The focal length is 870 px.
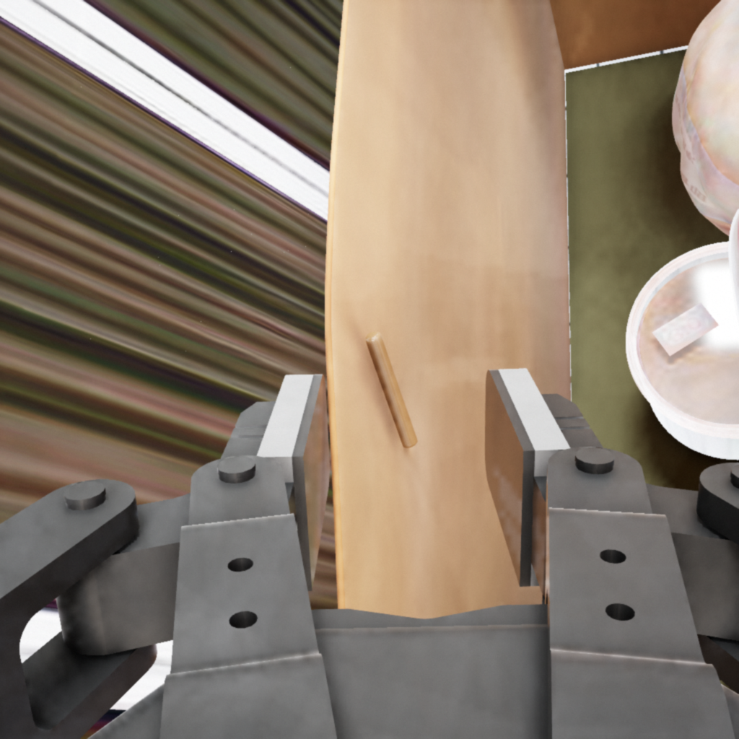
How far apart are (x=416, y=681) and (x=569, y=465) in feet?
0.149

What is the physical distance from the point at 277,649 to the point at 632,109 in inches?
18.06

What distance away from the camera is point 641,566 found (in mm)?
82

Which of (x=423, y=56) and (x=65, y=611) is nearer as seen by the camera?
(x=65, y=611)

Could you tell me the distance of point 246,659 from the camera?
7.1 centimetres

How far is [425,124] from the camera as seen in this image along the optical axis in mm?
227

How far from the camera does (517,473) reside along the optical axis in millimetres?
126

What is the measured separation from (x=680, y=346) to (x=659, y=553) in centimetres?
29.6

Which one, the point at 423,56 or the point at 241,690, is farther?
the point at 423,56

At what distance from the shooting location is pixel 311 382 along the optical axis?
14.9 centimetres

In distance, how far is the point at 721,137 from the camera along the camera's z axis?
0.297 meters

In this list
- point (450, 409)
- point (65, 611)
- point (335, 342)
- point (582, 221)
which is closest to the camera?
point (65, 611)

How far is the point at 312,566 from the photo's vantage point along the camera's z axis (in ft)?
0.424

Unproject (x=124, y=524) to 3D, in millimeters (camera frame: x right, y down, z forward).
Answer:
(-30, 19, 107)

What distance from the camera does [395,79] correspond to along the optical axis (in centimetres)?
20.6

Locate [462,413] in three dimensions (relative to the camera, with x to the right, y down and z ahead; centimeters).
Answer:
(2.6, 1.2, 23.7)

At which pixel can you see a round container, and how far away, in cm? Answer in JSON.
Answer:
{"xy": [683, 331], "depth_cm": 36.2}

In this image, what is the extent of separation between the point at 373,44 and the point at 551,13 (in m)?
0.293
